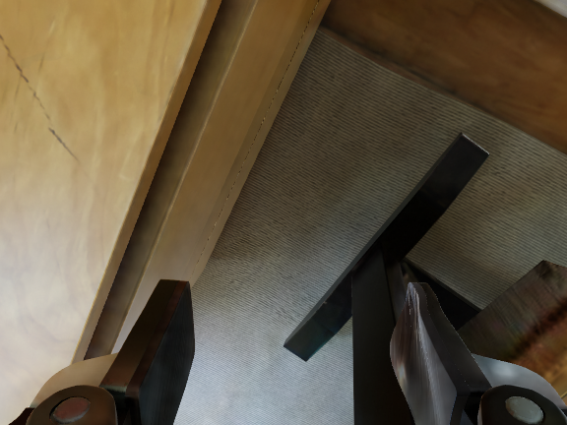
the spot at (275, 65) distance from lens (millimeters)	425
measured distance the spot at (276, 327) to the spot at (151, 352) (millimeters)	1101
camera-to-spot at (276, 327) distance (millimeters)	1144
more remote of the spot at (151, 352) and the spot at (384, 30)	spot at (384, 30)
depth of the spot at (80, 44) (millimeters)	215
